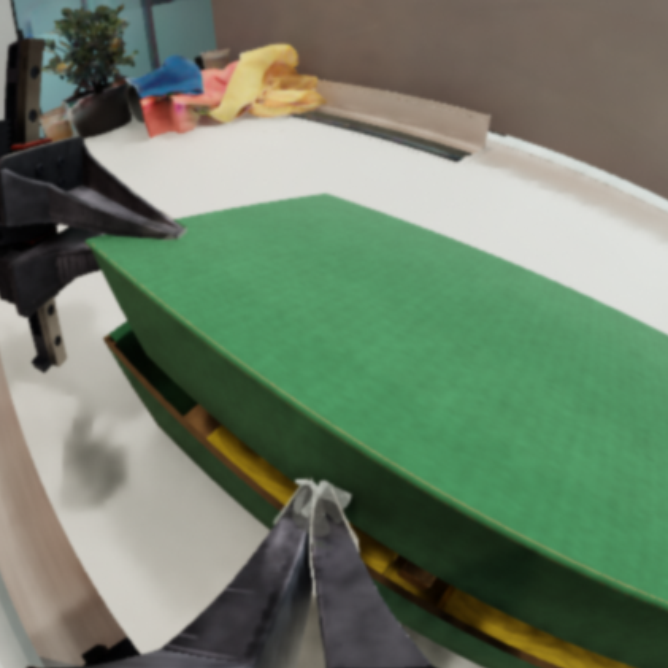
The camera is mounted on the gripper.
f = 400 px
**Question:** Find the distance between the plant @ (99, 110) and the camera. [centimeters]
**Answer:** 63.7 centimeters

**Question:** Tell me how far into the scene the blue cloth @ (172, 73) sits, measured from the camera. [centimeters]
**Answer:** 58.6 centimeters

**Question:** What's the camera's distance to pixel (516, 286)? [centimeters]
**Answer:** 16.6 centimeters

